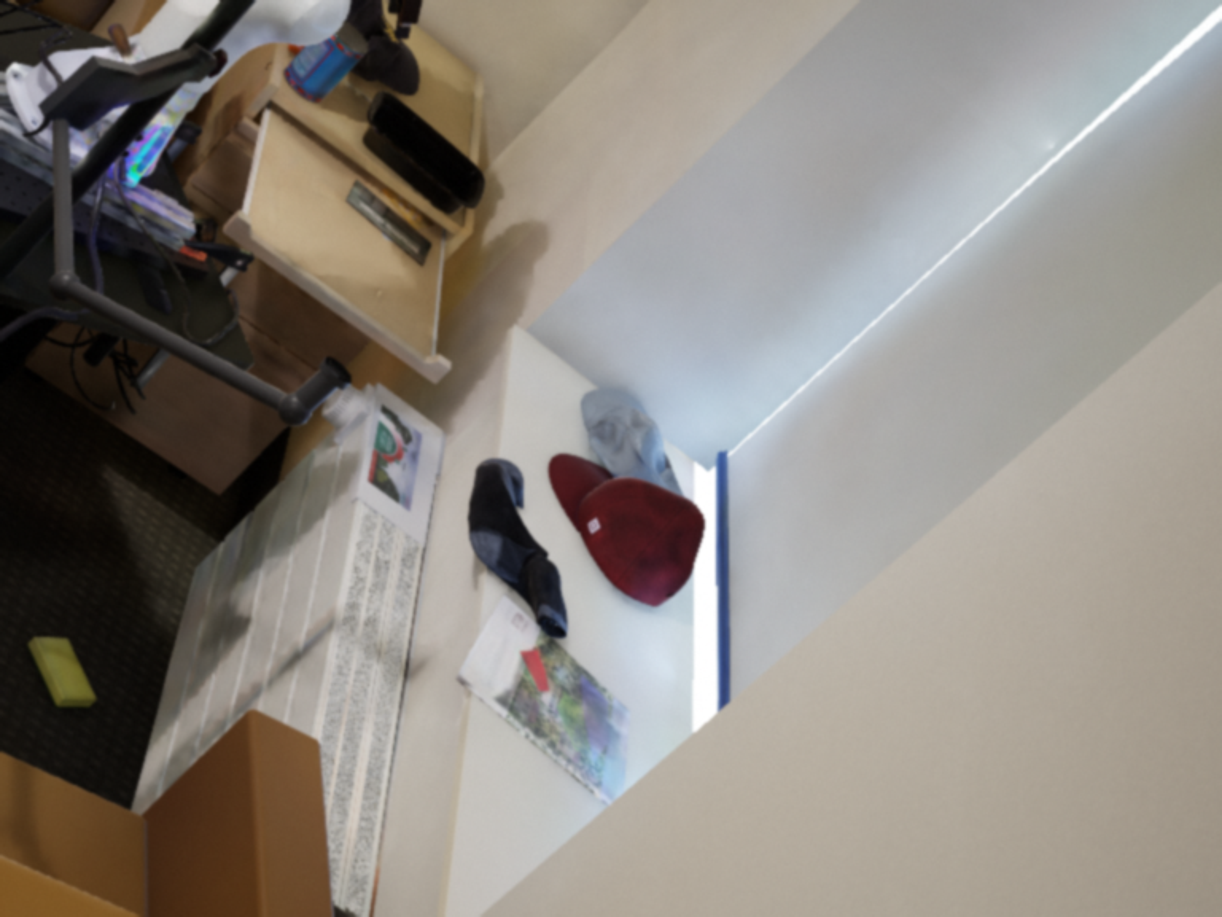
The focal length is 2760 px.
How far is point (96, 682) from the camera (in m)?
4.143
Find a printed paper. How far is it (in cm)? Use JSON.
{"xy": [517, 686], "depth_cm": 339.4}
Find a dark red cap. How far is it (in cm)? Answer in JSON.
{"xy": [629, 519], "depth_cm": 375.3}
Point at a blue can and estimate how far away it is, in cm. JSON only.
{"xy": [333, 54], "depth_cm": 413.6}
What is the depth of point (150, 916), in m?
3.093
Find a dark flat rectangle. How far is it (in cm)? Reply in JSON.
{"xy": [358, 199], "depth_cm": 415.9}
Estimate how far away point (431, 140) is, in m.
4.322
